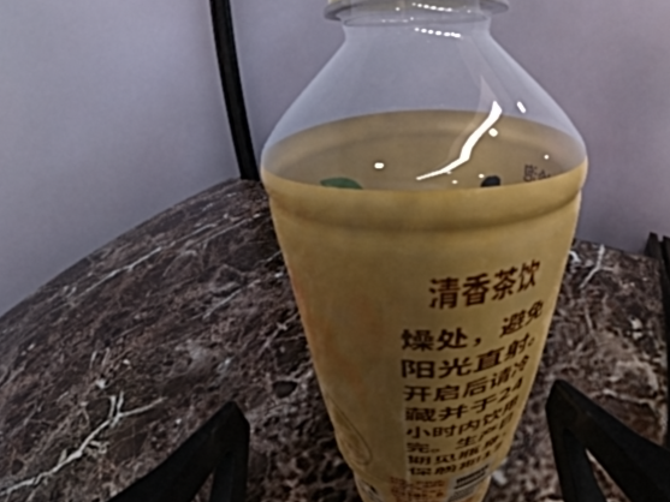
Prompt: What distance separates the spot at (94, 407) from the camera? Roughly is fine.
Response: 9 inches

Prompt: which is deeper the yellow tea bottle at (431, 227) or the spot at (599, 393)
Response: the spot at (599, 393)

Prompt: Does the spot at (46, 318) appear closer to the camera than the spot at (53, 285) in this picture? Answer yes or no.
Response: yes

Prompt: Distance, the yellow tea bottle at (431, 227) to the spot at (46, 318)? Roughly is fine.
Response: 19 inches

